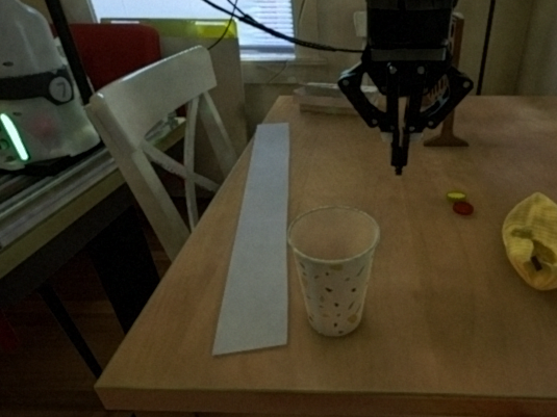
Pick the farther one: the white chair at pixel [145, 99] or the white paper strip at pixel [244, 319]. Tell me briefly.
The white chair, it's more distant.
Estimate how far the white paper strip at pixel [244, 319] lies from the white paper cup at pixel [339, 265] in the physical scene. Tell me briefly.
Estimated: 15.1 cm.
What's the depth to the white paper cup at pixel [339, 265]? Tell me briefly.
It's about 32.9 cm away.
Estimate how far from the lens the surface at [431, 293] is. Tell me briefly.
Approximately 42.2 cm.
